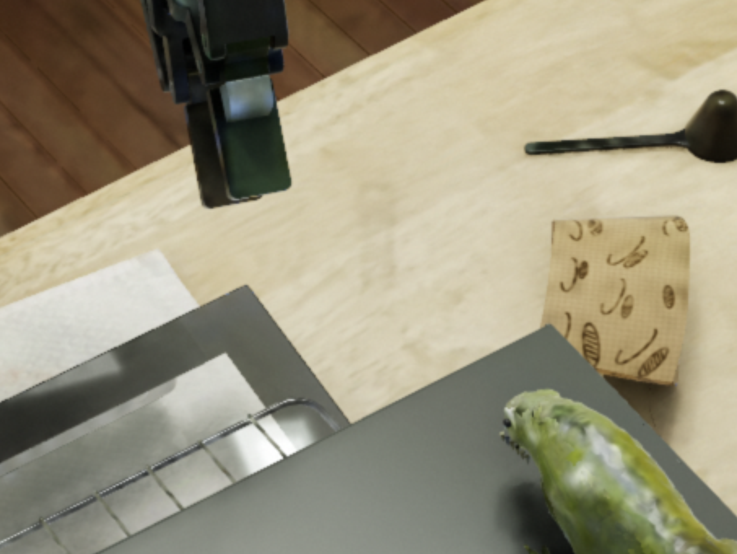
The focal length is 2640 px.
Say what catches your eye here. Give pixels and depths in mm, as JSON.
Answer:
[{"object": "brown patterned sleeve", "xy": [610, 316], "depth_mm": 1164}, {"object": "black utensil", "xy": [731, 132], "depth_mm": 1285}]

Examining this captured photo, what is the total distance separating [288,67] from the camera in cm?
268.6

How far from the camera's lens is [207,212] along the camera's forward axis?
126.3 centimetres

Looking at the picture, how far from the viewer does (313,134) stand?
130.2 centimetres

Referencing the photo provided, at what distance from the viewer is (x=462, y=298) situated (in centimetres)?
122.7

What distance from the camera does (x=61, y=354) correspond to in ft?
3.92

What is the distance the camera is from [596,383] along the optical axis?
3.006ft

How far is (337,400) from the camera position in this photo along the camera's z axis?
46.57 inches

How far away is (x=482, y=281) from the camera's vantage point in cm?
123.6

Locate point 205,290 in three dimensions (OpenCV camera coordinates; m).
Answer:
(-0.076, 0.006, 1.228)

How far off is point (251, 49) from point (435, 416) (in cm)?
14.4

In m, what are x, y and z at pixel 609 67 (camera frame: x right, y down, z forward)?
(0.121, -0.105, 1.340)
